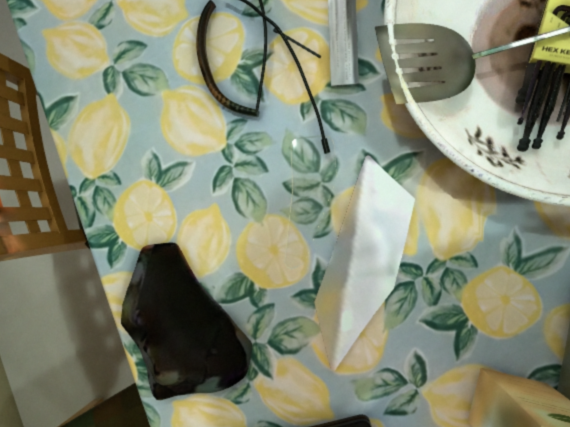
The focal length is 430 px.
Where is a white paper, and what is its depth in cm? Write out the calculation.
Location: (339, 294)
Endpoints: (329, 364), (394, 180)
Size in pixels = √((394 − 329)² + (364 − 180)²) = 195 px
Real size ≈ 20.4 cm
Depth = focal length × real size ÷ size in pixels = 430 × 20.4 ÷ 195 = 45.0 cm
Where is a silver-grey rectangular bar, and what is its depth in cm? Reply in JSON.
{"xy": [342, 43], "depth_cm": 43.9}
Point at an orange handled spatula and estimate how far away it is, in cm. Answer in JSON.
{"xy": [451, 50], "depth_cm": 37.8}
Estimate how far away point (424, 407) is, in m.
0.44
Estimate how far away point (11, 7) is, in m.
0.51
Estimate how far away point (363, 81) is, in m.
0.44
